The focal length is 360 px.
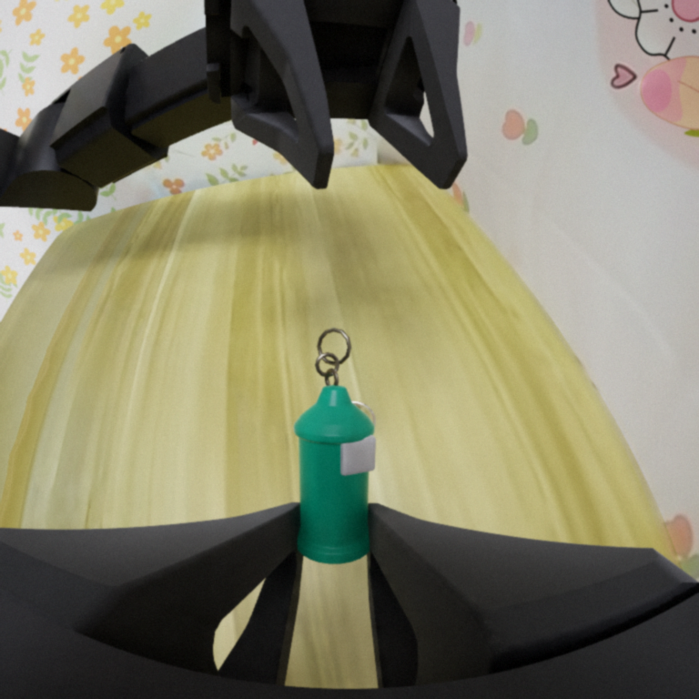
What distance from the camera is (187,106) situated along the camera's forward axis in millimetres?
199

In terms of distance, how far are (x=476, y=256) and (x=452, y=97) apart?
0.898 feet

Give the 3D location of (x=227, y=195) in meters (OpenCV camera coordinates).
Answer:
(-0.167, -0.211, 0.446)

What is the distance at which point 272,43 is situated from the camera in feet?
0.239

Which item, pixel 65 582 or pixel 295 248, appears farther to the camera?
pixel 295 248

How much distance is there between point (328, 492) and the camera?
0.072m

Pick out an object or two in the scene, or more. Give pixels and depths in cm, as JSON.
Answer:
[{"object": "green charm", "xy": [326, 453], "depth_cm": 7.1}]

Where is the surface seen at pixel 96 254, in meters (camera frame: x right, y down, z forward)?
(-0.321, -0.121, 0.373)

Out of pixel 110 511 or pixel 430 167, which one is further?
pixel 110 511

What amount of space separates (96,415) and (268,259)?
20.9 centimetres

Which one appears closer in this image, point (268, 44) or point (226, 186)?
point (268, 44)

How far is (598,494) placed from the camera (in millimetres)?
179

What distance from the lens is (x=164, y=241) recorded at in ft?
1.229

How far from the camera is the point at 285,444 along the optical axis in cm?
21.3

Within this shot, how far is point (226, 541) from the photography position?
0.037 meters

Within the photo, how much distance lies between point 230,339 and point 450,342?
0.548 ft

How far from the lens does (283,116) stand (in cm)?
10.8

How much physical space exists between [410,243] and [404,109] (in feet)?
0.752
